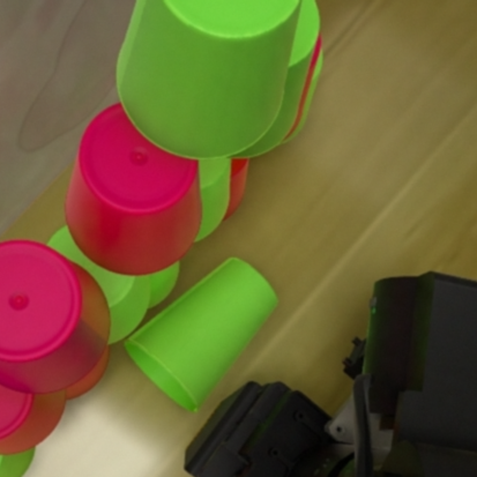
Quick check: the green cup at (229, 317) wider than 2 centimetres?
Answer: Yes.
Okay, and how long is the green cup at (229, 317)? In cm, please. Tell me briefly.
Answer: close to 9.8 centimetres
